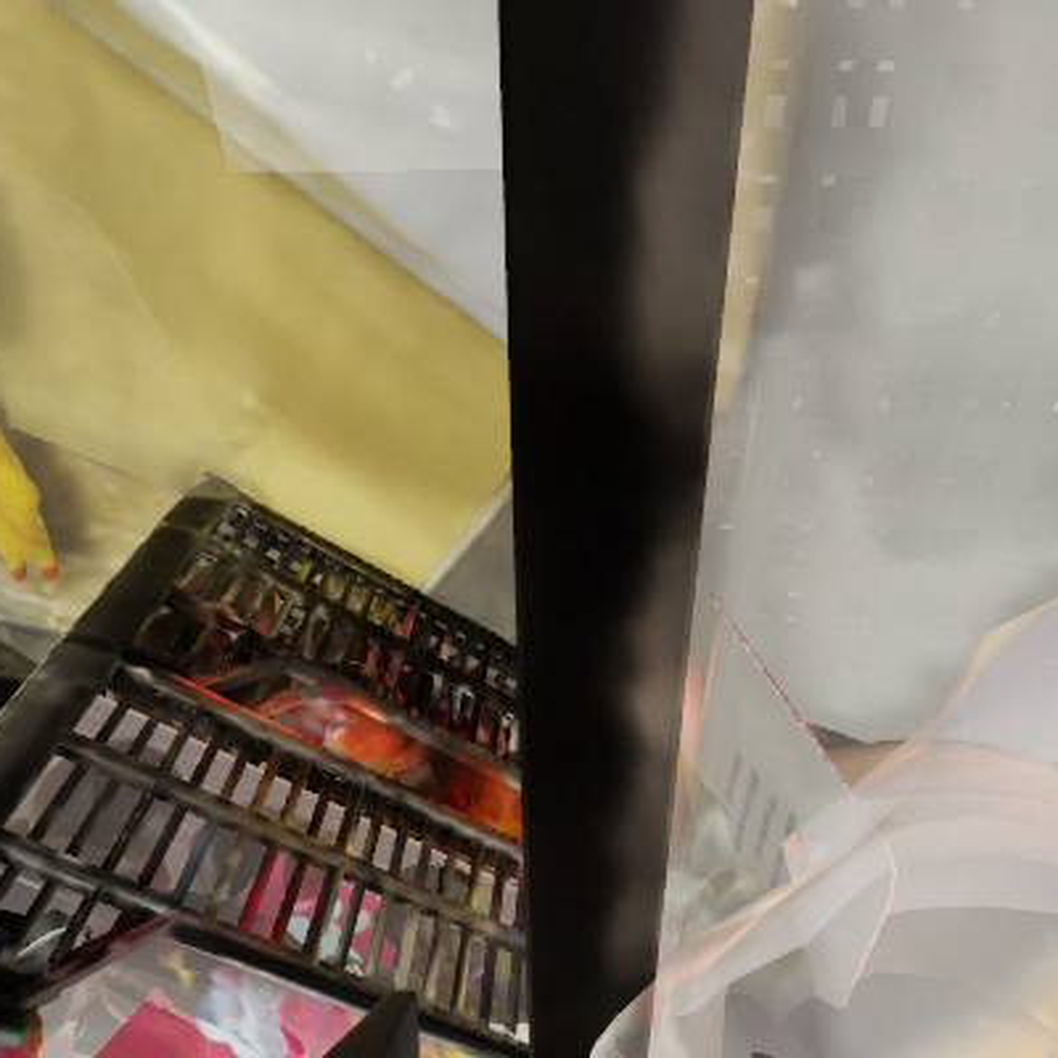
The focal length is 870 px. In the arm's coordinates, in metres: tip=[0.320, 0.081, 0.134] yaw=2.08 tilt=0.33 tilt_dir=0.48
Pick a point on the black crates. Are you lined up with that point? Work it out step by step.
Black crates: at (178, 543)
Where the gripper would land: (576, 789)
Gap right in the image ≈ -0.194 m
Gap up in the image ≈ -0.120 m (as if seen from straight overhead; perspective puts the point's pixel above the landing spot)
Image right, in the arm's axes = (cos(yaw), sin(yaw)) = (cos(2.08), sin(2.08)) = (-0.487, 0.873)
Image up, in the arm's axes = (-sin(yaw), cos(yaw)) = (-0.873, -0.487)
Move = gap right * image right + gap up * image up = -0.194 * (-0.487, 0.873) + (-0.120) * (-0.873, -0.487) = (0.199, -0.111) m
Target = tip + move = (0.320, 0.081) + (0.199, -0.111) = (0.519, -0.030) m
Length of the move = sqrt(0.199^2 + (-0.111)^2) = 0.228 m
Lined up (within 0.02 m)? 0.228 >= 0.02, so no
